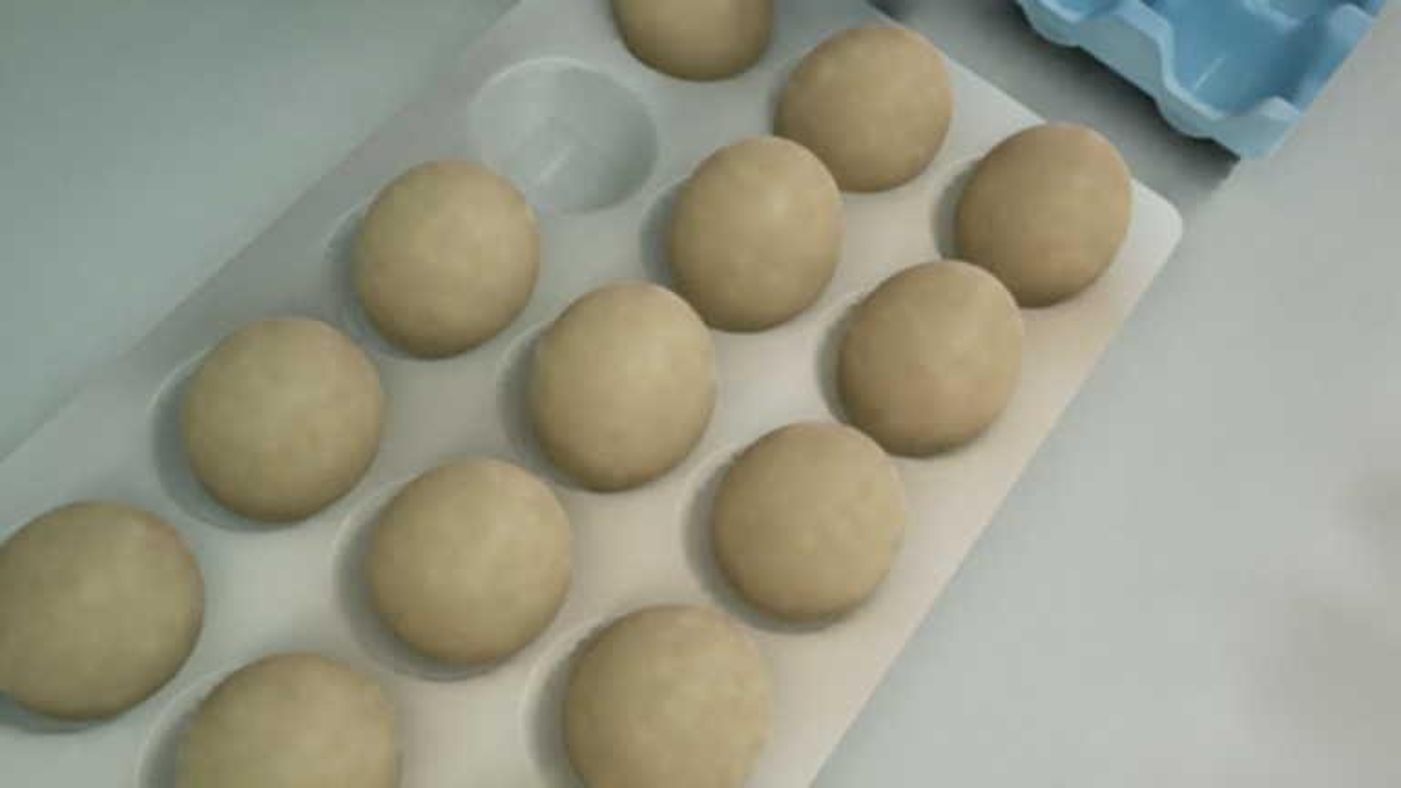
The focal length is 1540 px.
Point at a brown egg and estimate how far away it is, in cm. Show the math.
Position in the image: (639, 411)
Edges: (532, 430), (711, 341)
Apparent size = √((711 - 532)² + (430 - 341)²) = 200 px
Actual size ≈ 4.4 cm
Distance = focal length × actual size / apparent size = 1540 × 4.4 / 200 = 33.9 cm
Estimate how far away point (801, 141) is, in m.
0.381
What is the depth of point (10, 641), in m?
0.281
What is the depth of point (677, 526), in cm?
33.3
